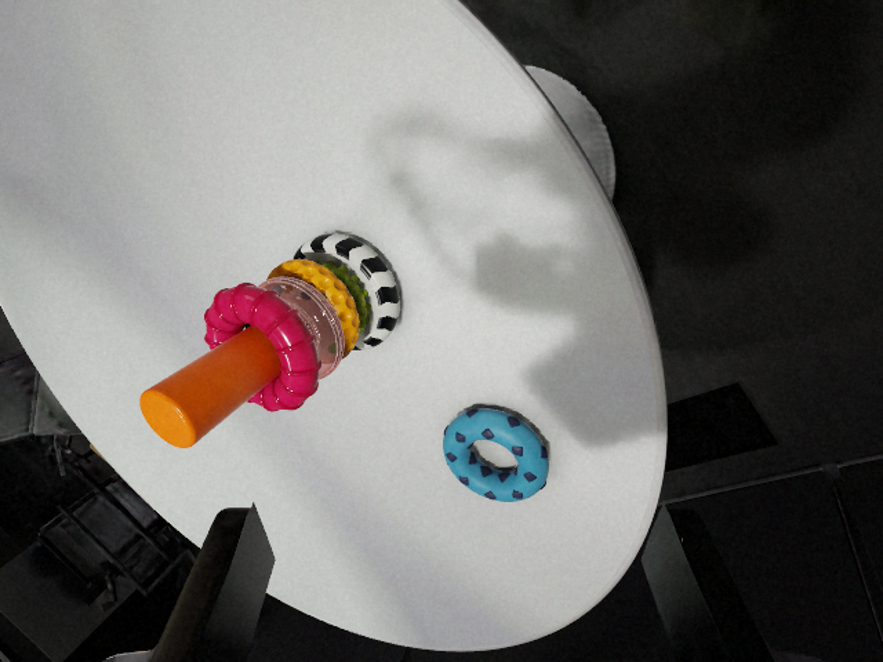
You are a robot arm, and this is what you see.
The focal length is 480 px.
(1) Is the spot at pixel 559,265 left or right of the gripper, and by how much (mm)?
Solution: 79 mm right, roughly.
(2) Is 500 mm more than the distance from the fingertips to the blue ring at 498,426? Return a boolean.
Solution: True
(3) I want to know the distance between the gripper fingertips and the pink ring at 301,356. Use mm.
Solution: 215 mm in a straight line.
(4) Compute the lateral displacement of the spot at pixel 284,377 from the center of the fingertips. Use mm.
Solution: 107 mm left or so.
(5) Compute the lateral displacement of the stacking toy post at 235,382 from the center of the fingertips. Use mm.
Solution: Maybe 128 mm left.
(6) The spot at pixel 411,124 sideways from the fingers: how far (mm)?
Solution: Looks like 24 mm left.
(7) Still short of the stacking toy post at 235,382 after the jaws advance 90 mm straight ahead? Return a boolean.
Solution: True
